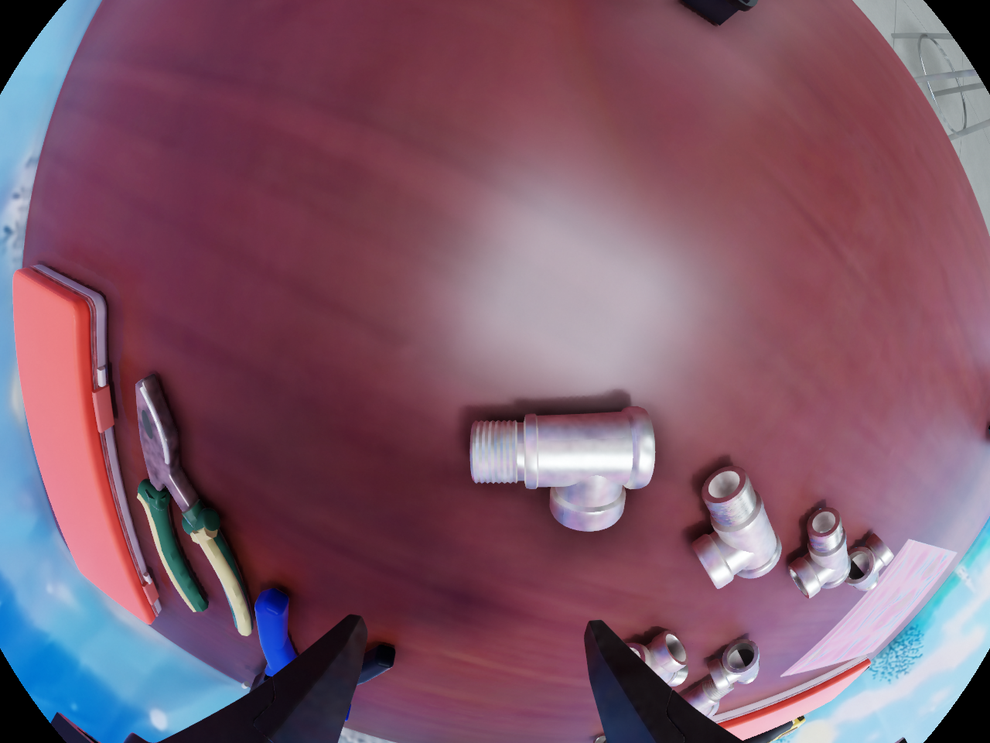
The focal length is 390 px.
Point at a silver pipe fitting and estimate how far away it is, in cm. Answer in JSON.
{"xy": [567, 460], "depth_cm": 10.6}
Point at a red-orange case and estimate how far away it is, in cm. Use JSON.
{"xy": [79, 473], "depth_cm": 11.8}
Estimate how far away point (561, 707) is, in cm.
20.3
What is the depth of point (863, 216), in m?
0.100
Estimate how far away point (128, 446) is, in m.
0.135
